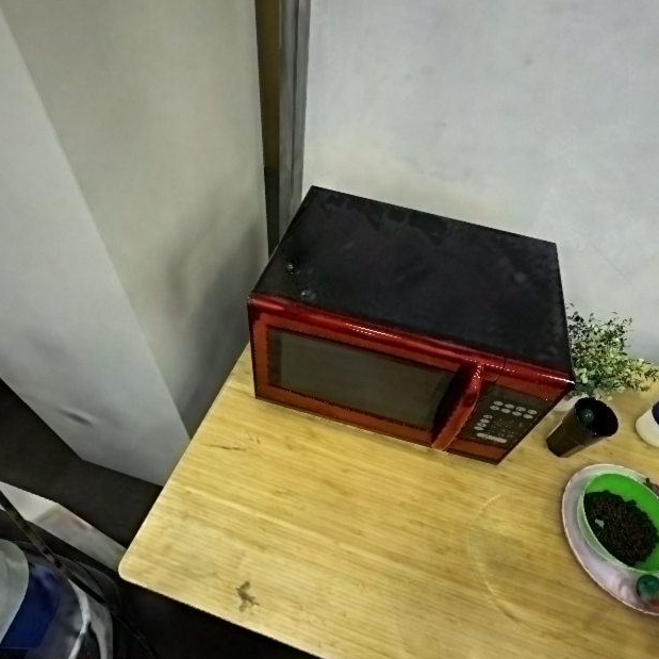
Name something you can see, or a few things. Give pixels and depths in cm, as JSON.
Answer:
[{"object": "toy strawberry", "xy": [654, 589], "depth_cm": 62.7}, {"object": "green plant", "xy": [587, 377], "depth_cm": 74.8}, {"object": "bright green bowl", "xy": [604, 501], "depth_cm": 72.7}, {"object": "dark cup", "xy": [571, 430], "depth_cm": 73.0}]

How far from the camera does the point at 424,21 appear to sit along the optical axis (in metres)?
0.684

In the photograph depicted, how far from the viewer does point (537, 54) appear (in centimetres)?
66.9

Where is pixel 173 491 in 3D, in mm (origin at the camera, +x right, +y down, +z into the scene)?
(-268, 279, 712)

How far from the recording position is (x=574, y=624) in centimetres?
62.5

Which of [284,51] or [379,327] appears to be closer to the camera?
[379,327]

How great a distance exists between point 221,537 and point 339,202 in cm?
62.3

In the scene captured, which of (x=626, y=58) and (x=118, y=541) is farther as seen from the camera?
(x=118, y=541)

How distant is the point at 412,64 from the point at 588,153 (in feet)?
1.167

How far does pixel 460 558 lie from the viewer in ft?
2.211

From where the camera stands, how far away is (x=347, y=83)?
0.783 meters

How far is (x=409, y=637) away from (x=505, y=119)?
0.875 meters

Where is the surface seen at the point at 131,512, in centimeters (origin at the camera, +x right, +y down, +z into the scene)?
(-68.9, 64.2, 144.9)

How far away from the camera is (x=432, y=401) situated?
0.666 m

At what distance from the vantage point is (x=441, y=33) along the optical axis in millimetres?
688

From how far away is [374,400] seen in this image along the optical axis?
2.320 feet

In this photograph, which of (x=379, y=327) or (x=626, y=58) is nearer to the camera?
(x=379, y=327)

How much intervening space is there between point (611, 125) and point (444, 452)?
2.140ft
